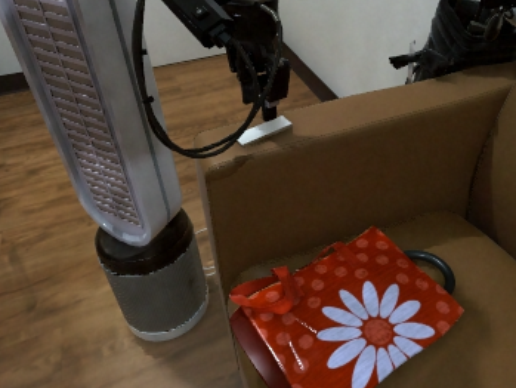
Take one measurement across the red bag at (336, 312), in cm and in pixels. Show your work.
True size: about 28.9 cm
Endpoints: (260, 376), (406, 255)
Apparent size = sqrt((406 - 260)^2 + (376 - 255)^2) = 190 px
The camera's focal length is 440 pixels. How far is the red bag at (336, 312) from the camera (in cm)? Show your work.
Distance = focal length * true size / apparent size = 440 * 28.9 / 190 = 66.9 cm
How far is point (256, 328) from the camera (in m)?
0.605
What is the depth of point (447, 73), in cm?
86.3
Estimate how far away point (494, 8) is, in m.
0.773
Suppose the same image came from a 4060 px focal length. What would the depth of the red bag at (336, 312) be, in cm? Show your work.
Distance = focal length * true size / apparent size = 4060 * 28.9 / 190 = 617.5 cm
